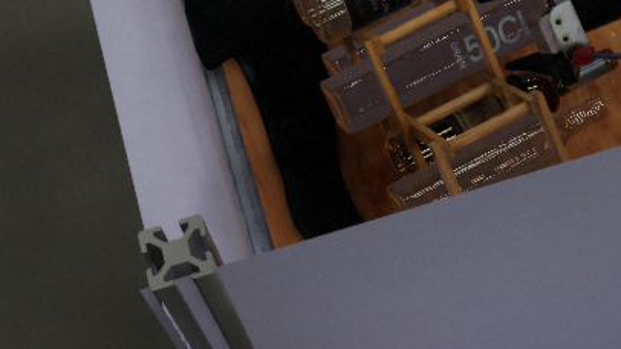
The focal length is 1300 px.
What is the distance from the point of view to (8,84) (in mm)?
2657

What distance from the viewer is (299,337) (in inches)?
26.83

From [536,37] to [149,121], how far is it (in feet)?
2.29

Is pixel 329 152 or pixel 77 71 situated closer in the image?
pixel 329 152

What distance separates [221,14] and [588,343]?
98.6cm

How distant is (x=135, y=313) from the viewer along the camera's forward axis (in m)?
2.40

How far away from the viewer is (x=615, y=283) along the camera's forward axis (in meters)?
0.74

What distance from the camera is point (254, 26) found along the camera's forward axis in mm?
1714

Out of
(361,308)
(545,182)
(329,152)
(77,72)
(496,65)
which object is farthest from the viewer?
(77,72)

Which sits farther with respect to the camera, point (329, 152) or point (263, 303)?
point (329, 152)

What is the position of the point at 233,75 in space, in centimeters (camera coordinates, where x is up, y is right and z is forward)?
(13.0, -10.2, 170.6)

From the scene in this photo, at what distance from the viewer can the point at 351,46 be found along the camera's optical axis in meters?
1.52

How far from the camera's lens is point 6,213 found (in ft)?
8.28

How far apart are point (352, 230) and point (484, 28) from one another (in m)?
0.90

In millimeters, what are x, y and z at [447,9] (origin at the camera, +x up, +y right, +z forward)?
(182, 151, 1434)

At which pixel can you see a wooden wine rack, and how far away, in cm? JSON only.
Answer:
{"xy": [513, 101], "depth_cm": 141.4}

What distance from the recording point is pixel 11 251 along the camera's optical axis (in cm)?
248.5

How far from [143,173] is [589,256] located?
0.24 metres
